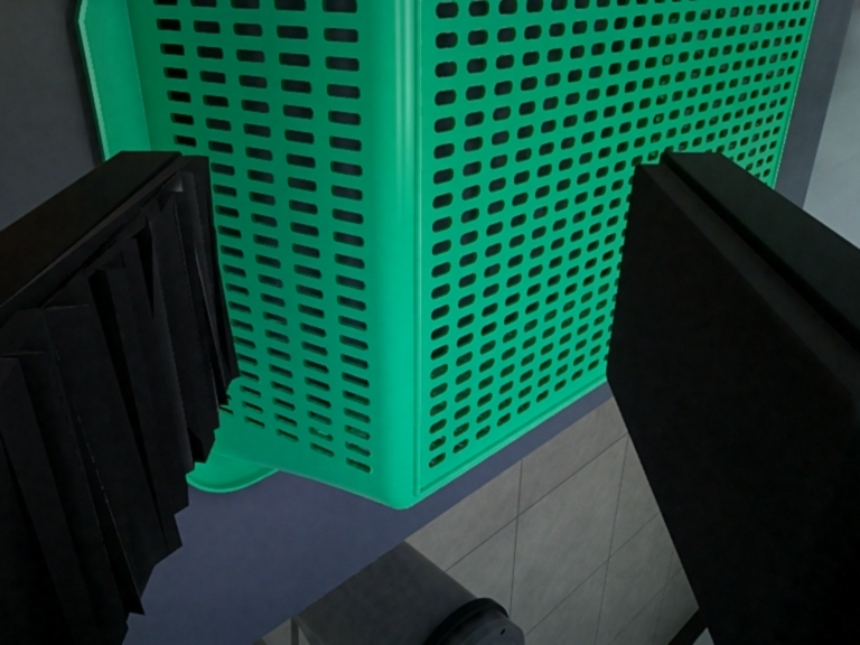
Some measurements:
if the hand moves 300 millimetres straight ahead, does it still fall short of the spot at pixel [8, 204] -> no
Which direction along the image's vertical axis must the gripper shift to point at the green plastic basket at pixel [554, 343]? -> down
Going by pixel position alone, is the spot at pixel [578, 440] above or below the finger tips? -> below
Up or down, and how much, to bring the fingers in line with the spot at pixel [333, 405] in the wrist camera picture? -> down 106 millimetres
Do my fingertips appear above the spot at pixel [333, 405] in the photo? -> yes
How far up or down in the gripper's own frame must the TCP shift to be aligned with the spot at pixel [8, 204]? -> down 39 millimetres
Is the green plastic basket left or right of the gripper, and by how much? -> right 51 millimetres
